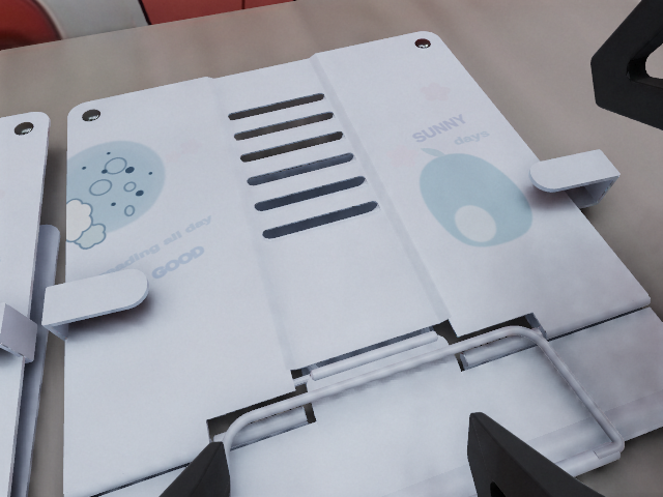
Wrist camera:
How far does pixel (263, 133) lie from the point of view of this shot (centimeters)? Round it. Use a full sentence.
The depth of pixel (263, 133) is 24 cm.
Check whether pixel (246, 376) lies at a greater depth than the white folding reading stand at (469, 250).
No.
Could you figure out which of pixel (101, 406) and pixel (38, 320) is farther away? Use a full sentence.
Of pixel (101, 406) and pixel (38, 320), the one farther from the camera is pixel (38, 320).
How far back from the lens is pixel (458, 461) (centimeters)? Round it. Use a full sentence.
Pixel (458, 461) sits 14 cm from the camera.
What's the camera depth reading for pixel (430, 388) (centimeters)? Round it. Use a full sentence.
The range from the camera to pixel (430, 388) is 15 cm.
